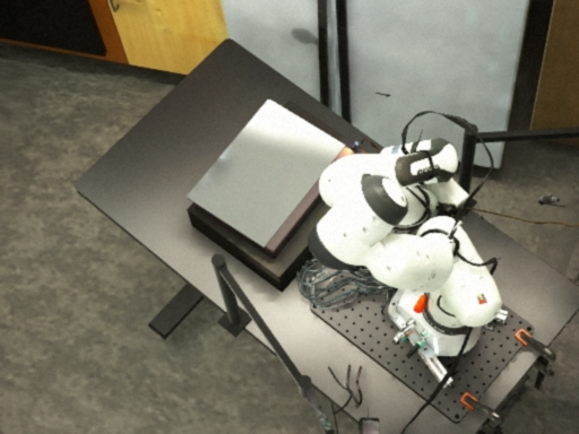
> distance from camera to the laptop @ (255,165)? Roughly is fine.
Roughly 10 feet
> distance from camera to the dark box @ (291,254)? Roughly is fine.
Roughly 10 feet
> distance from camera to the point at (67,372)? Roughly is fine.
Roughly 12 feet
